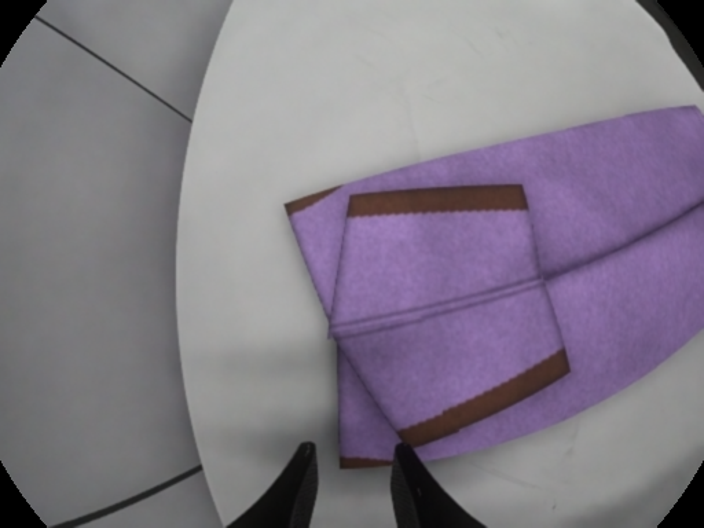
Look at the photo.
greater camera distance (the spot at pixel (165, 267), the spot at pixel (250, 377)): spot at pixel (165, 267)
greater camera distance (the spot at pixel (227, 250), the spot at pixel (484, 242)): spot at pixel (227, 250)
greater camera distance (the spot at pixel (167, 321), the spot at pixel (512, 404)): spot at pixel (167, 321)
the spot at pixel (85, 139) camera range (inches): 6
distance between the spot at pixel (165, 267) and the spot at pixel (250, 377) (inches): 6
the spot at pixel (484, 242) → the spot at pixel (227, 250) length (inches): 7
